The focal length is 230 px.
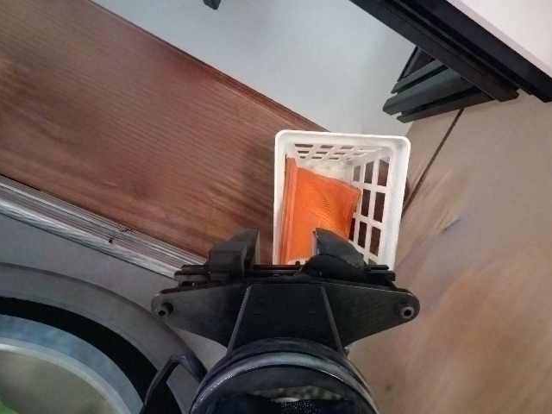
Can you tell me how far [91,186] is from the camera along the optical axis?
9.11 inches

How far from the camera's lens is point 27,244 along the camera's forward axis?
178 millimetres

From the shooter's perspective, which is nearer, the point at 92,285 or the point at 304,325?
the point at 304,325

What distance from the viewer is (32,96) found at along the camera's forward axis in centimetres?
21.4

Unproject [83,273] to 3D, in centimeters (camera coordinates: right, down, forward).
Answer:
(-13.6, 4.7, 17.4)

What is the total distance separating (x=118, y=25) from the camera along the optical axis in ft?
0.674

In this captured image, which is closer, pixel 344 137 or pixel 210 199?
pixel 344 137

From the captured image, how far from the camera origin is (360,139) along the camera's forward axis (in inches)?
6.91

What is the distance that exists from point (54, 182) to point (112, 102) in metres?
0.093

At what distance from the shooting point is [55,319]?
0.132 m

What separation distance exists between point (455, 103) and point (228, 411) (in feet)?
0.920

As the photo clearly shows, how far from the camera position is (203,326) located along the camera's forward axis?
91 mm

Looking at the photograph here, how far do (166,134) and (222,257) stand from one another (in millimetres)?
170

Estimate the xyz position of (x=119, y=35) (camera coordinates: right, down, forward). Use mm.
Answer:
(-132, -146, 207)

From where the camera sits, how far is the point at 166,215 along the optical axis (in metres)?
0.239

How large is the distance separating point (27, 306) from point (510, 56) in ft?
1.016

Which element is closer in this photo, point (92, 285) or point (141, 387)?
point (141, 387)
